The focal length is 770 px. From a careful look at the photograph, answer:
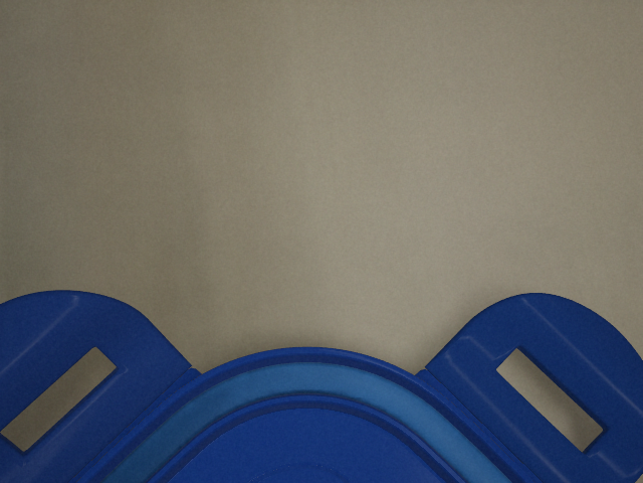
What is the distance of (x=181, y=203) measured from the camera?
0.445 ft

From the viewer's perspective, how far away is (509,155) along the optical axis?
14.0 cm

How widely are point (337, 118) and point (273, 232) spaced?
0.025 metres

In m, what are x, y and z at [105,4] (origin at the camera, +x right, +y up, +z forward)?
(-0.041, 0.045, 0.147)

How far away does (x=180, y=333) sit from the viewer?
0.129m

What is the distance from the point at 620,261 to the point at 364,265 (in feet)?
0.146

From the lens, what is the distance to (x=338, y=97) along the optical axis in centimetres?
14.3

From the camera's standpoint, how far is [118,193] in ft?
0.446

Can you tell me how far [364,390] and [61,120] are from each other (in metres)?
0.073

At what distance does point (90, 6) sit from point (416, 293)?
0.082 meters

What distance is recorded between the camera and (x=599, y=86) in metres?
0.145

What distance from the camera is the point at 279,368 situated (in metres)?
0.117

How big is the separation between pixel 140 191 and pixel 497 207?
6.3 cm

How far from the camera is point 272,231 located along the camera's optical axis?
0.134 m

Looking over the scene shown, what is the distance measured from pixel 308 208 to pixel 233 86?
2.8 cm

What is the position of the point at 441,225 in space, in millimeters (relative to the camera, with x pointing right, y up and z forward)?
(21, 3, 136)

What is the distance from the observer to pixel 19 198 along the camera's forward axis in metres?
0.135

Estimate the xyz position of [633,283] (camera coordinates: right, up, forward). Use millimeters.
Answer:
(54, -7, 133)
